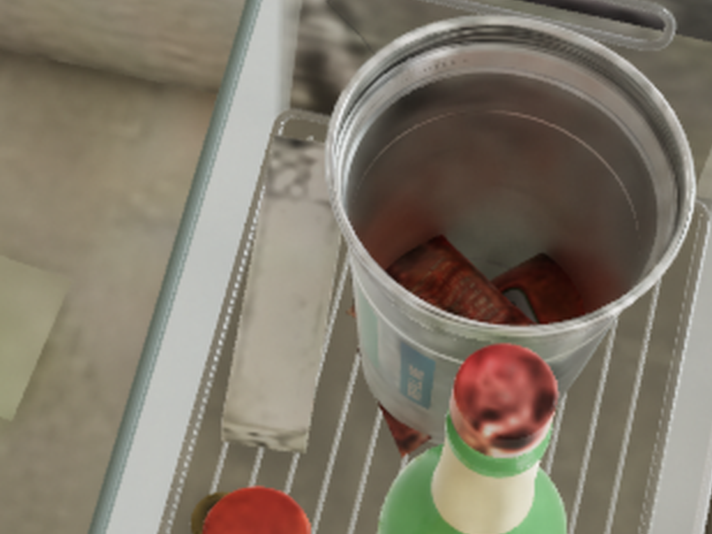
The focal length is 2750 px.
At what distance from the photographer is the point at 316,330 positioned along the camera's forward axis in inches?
32.22

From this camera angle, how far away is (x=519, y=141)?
790mm

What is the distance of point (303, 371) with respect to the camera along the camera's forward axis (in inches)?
31.98

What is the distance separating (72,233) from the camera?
85.0cm

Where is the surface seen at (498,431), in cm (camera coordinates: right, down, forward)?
(3.3, 3.8, 63.4)

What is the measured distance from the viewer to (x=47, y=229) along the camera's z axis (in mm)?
850

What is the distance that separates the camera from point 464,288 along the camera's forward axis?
2.678 ft

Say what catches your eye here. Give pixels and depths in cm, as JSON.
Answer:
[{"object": "flat rectangular packet", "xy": [298, 337], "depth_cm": 81.7}, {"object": "green bottle", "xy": [457, 528], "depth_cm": 68.5}, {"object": "grey tapered container", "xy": [429, 123], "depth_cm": 77.8}]

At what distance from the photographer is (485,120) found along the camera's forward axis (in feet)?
2.570

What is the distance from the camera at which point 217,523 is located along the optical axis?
62.2cm

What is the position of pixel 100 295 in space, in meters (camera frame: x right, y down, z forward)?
(-0.078, 0.009, 0.842)
